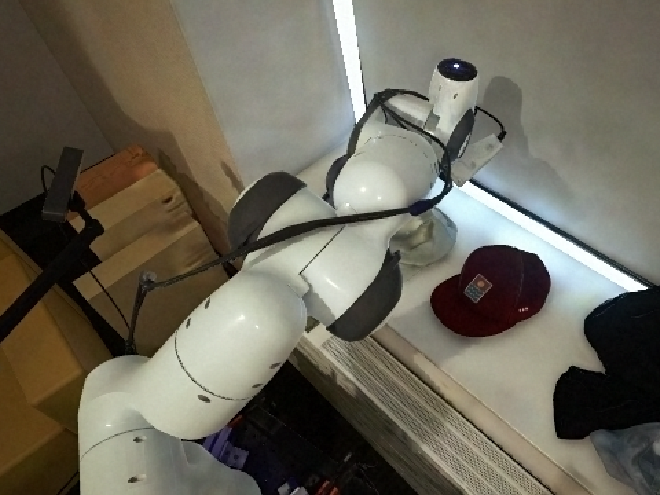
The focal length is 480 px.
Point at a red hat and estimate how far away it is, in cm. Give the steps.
Position in the image: (473, 292)
Edge pixels: (453, 331), (534, 253)
Size in the image = sqrt((534 - 453)^2 + (331 - 253)^2) = 112 px
True size ≈ 26.1 cm
Distance from the camera = focal length * true size / size in the image = 480 * 26.1 / 112 = 111.9 cm
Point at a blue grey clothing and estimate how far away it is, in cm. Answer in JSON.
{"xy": [649, 458], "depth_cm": 85.0}
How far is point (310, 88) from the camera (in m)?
1.30
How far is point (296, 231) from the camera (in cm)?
48.7
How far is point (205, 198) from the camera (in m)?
1.73
